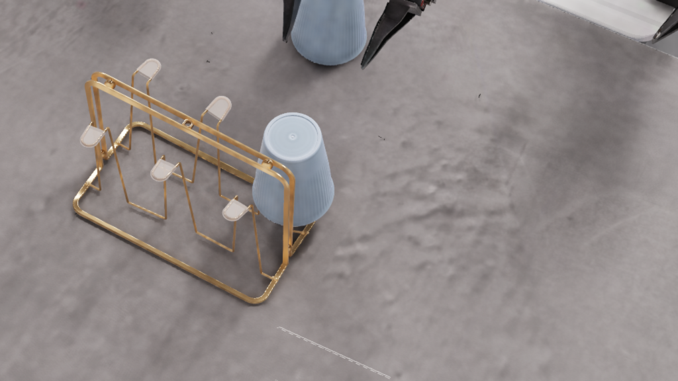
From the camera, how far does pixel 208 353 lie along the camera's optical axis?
1887 mm

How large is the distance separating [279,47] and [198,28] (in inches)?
3.68

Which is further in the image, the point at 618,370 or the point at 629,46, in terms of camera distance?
the point at 629,46

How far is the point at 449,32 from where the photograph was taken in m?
2.118

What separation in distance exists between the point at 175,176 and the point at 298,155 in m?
0.204

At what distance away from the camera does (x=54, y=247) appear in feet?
6.372

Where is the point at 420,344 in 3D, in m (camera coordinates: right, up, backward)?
(0.083, -0.156, -1.905)

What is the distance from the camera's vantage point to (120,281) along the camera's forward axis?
1.925 m

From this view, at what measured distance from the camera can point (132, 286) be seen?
1922 millimetres

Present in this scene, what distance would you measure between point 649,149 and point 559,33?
0.582ft

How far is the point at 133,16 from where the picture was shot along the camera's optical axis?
210.5cm

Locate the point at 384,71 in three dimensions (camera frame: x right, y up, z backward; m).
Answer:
(0.050, 0.132, -2.084)

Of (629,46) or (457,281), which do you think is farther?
(629,46)

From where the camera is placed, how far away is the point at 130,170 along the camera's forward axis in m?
1.997

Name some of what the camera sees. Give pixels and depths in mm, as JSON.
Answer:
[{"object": "gold cup holder", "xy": [148, 70], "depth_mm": 1892}]

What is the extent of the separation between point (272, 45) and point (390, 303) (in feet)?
1.138

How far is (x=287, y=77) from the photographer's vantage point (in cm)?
207.3

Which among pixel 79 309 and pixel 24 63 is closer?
pixel 79 309
